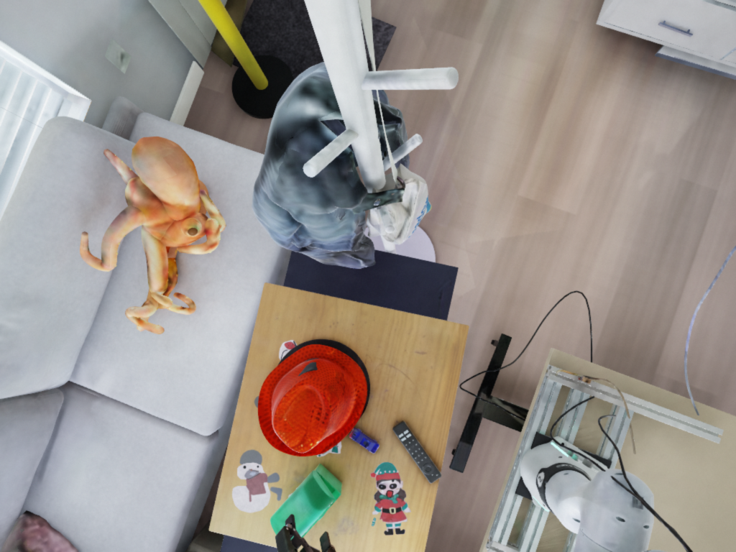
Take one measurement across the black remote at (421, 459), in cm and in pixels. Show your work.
Actual span ≈ 15.1 cm
Endpoints: (397, 424), (436, 480)
Apparent span = √((436 - 397)² + (480 - 424)²) = 68 px
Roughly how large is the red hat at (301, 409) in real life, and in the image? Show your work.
Actual span ≈ 26.1 cm
Endpoints: (269, 443), (352, 359)
Apparent span = √((352 - 269)² + (443 - 359)²) = 118 px
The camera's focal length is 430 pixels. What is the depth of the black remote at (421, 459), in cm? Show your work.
Distance from the camera = focal length × actual span / apparent span = 430 × 15.1 / 68 = 95.5 cm
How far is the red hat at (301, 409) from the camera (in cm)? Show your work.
Distance from the camera = focal length × actual span / apparent span = 430 × 26.1 / 118 = 95.1 cm
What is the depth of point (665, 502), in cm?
114.5
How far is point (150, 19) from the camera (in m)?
1.651
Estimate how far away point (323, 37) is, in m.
0.348
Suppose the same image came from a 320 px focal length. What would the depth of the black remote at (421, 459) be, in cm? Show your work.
Distance from the camera = focal length × actual span / apparent span = 320 × 15.1 / 68 = 71.1 cm
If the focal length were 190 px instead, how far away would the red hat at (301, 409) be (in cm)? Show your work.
Distance from the camera = focal length × actual span / apparent span = 190 × 26.1 / 118 = 42.0 cm
